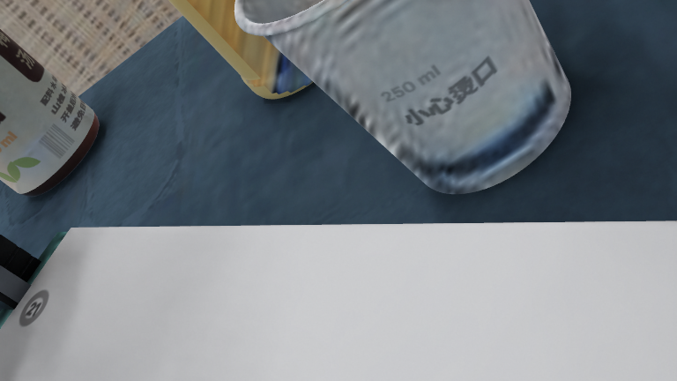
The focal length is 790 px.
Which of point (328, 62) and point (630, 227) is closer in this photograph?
point (630, 227)

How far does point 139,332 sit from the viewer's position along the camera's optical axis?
0.484ft

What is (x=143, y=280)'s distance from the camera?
6.26 inches

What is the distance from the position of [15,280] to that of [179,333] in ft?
0.21

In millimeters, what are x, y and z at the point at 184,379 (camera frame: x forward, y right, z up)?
(131, -25, -31)

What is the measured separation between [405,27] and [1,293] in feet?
0.38

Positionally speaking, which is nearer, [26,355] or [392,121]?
[26,355]

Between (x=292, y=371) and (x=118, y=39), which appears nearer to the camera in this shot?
(x=292, y=371)

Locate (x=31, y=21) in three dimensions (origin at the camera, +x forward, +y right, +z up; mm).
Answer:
(1085, -419, 230)

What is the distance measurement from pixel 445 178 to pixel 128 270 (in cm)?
11.1

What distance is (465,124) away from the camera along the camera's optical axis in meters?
0.22

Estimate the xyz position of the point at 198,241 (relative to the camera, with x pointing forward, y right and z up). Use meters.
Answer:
(0.157, -0.028, -0.010)

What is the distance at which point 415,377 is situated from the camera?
0.342 feet

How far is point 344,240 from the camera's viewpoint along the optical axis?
0.13 meters

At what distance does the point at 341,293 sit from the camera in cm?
12.3

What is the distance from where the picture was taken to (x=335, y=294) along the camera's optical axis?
0.12 metres

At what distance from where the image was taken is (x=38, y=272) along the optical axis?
0.623 feet

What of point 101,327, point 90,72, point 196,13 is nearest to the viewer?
point 101,327

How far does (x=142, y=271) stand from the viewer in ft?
0.53

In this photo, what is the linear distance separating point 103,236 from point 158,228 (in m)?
0.02

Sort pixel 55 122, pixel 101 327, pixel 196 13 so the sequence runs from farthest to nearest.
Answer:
pixel 55 122 → pixel 196 13 → pixel 101 327

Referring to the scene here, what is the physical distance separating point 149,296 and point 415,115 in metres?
0.10

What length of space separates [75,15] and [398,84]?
1.00 metres
